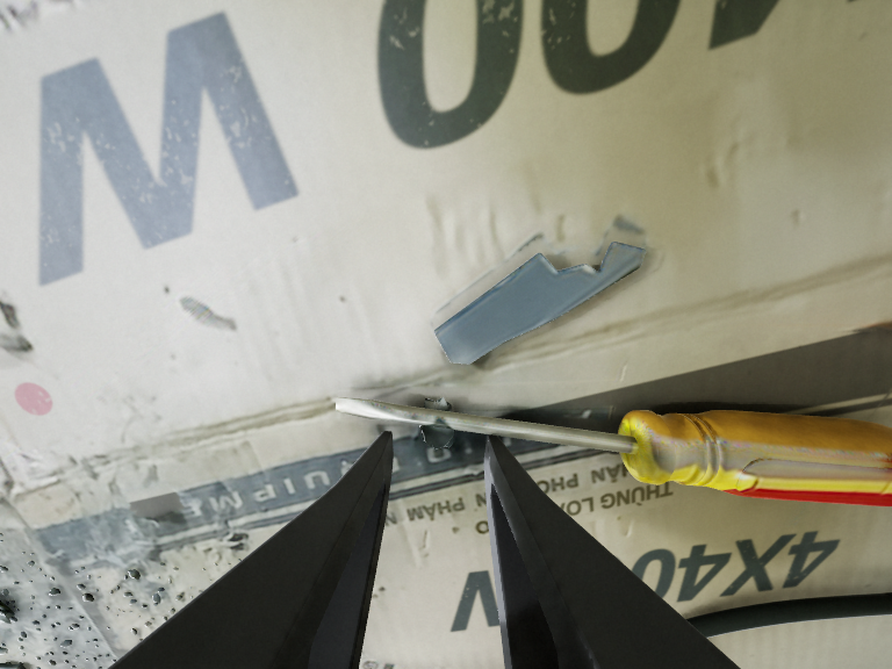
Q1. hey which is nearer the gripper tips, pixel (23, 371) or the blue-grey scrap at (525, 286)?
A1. The blue-grey scrap at (525, 286)

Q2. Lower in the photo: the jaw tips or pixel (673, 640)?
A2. Pixel (673, 640)

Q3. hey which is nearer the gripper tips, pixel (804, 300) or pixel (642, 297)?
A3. Pixel (642, 297)

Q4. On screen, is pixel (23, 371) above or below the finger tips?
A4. Above

